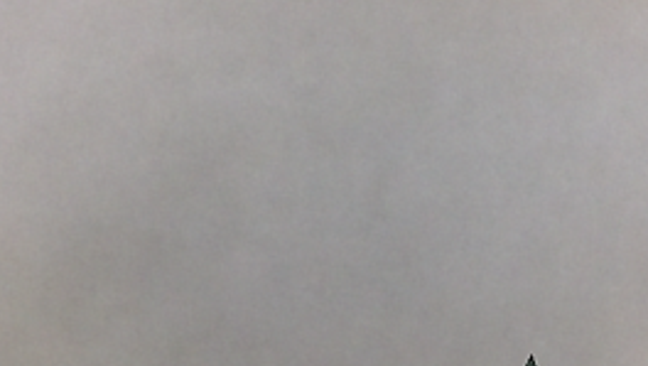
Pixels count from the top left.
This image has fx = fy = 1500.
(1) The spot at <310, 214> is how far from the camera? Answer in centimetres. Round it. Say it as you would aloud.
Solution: twenty-five centimetres
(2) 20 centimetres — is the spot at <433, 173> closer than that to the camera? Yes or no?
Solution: no
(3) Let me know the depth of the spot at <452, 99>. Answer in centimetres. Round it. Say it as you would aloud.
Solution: twenty-five centimetres
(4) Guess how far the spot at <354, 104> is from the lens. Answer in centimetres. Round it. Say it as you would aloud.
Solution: twenty-five centimetres
